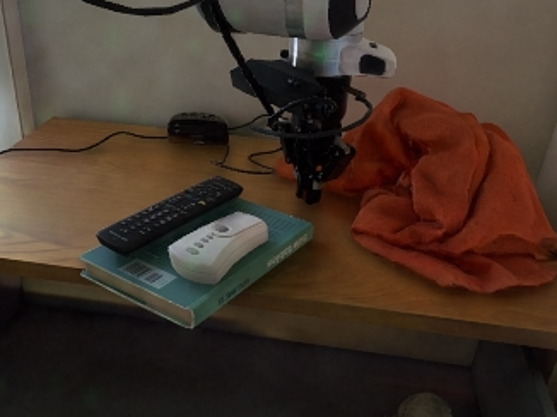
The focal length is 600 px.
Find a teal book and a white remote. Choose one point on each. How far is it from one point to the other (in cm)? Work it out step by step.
Teal book: at (154, 274), depth ≈ 63.2 cm
White remote: at (229, 233), depth ≈ 64.1 cm
Offset in the image plane ≈ 9.0 cm
Depth offset = 64.1 - 63.2 = 0.9 cm
Distance = √(offset in the image plane² + depth offset²) = √(9.0² + 0.9²) = 9.0 cm
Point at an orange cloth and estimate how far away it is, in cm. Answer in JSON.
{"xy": [419, 199], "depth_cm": 71.4}
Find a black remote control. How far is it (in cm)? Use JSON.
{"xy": [158, 229], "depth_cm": 66.4}
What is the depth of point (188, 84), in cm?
105.9
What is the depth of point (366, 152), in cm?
83.0
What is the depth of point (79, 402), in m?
0.82
